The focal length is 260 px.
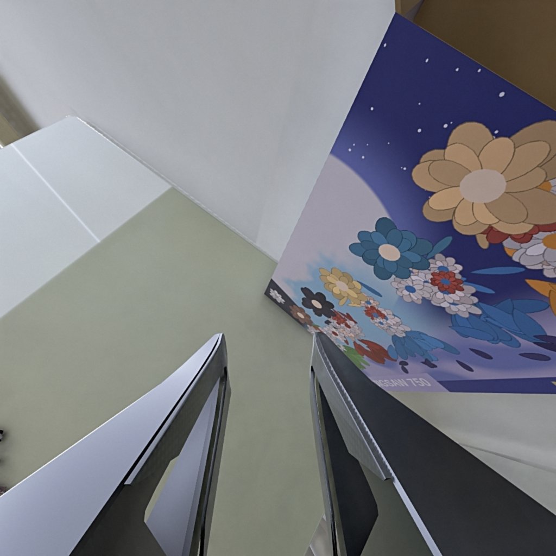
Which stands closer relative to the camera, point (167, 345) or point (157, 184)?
point (167, 345)

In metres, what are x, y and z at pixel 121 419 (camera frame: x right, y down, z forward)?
(-0.030, 0.027, 0.049)

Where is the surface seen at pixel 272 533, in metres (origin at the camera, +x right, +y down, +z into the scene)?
(-0.007, 0.336, 0.335)

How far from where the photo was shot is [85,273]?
41.0cm

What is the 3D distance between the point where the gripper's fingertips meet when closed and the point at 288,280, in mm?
266

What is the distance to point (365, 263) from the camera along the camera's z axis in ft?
0.781

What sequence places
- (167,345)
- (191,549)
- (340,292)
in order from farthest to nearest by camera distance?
(167,345), (340,292), (191,549)

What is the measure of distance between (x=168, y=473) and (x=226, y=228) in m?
0.389

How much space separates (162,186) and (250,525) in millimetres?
561

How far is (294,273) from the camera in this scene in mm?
336

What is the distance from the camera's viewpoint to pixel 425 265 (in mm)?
198

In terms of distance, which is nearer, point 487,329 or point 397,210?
point 397,210

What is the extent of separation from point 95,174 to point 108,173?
0.89 inches

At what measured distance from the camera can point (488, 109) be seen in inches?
4.62

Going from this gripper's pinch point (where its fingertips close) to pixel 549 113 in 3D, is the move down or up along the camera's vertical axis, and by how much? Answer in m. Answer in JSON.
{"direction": "up", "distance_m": 0.095}

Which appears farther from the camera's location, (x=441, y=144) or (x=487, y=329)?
(x=487, y=329)

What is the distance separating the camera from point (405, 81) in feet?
0.422

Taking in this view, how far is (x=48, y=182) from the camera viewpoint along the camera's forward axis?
456 millimetres

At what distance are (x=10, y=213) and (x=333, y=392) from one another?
59.8 cm

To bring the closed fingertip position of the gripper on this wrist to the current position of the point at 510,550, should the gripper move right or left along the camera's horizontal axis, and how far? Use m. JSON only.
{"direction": "right", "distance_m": 0.029}

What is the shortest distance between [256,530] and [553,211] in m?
0.449

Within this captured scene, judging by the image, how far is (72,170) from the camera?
474 mm

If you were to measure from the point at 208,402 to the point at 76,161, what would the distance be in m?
0.595

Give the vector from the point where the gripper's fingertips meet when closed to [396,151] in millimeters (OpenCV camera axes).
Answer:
(76, -103, 57)

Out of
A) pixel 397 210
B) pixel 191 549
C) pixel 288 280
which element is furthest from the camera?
pixel 288 280

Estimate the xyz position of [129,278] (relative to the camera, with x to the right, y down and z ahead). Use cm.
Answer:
(-24.5, 0.0, 42.1)

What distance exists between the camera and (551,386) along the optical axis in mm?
202
